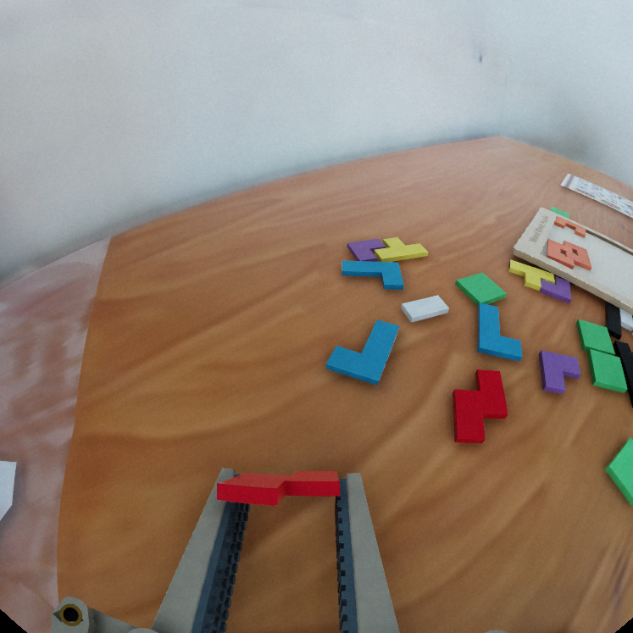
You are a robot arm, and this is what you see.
Depth check: which is nearer the camera, the light wooden puzzle tray seen at (614, 273) or the green square block seen at (619, 469)?
[A] the light wooden puzzle tray
[B] the green square block

B

how far behind the red zigzag block seen at (308, 481), depth-wise, is the spot at pixel (309, 326)?
[A] 18.2 cm
[B] 7.8 cm
[C] 11.9 cm
[D] 27.9 cm

C

Estimate the camera's range to the spot at pixel (195, 266).
[A] 15.2 cm
[B] 42.1 cm
[C] 9.1 cm
[D] 25.3 cm

D

